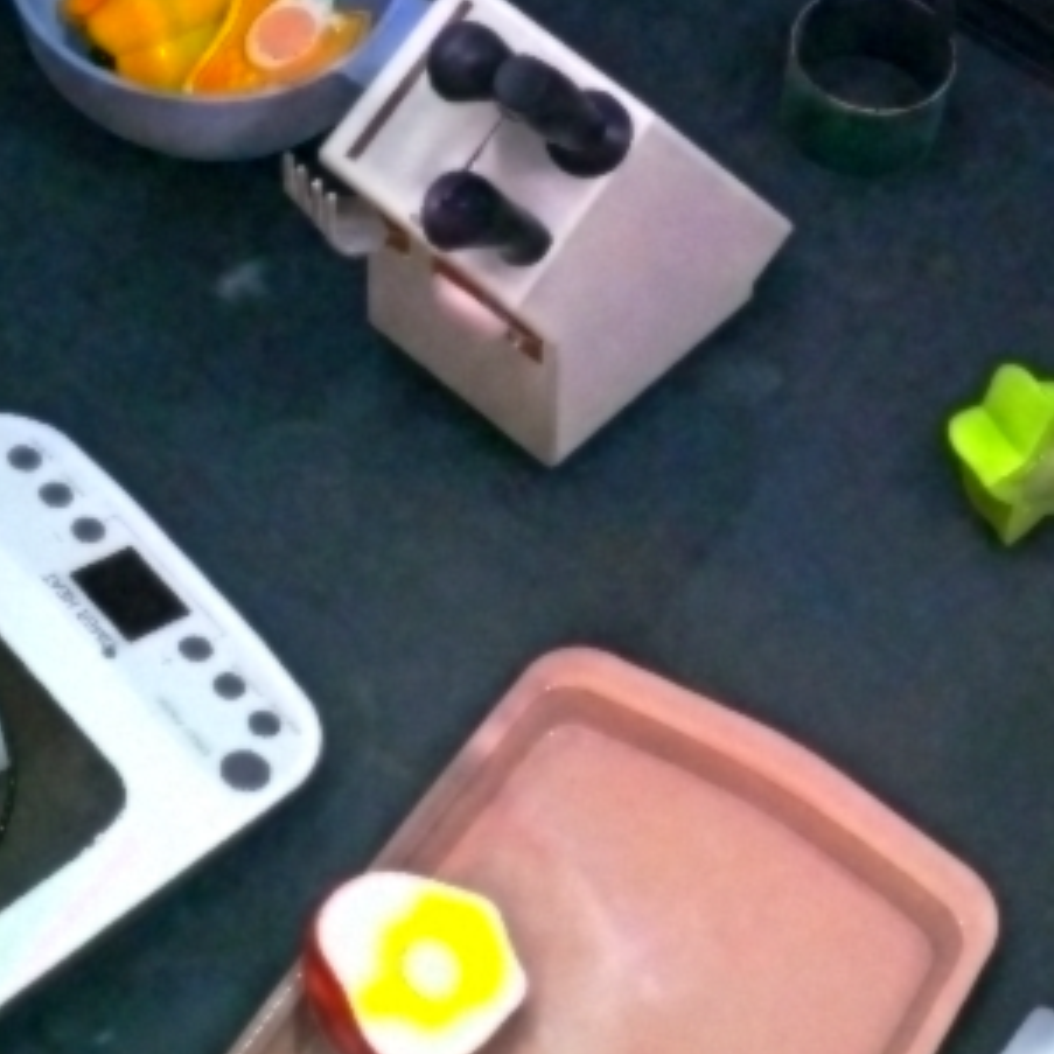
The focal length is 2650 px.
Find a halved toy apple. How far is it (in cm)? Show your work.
Location: (449, 968)
Endpoints: (312, 1013), (503, 930)
Size in the image = √((503 - 312)² + (1013 - 930)²) = 208 px
Physical size ≈ 5.3 cm
Distance = focal length × physical size / size in the image = 2650 × 5.3 / 208 = 67.5 cm
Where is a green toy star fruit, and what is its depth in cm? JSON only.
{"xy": [1048, 439], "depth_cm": 76.1}
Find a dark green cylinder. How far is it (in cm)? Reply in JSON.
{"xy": [828, 134], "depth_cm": 84.3}
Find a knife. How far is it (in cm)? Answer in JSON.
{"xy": [456, 211], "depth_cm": 63.0}
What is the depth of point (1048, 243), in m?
0.852
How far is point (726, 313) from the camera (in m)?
0.808
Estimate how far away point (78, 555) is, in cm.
71.1
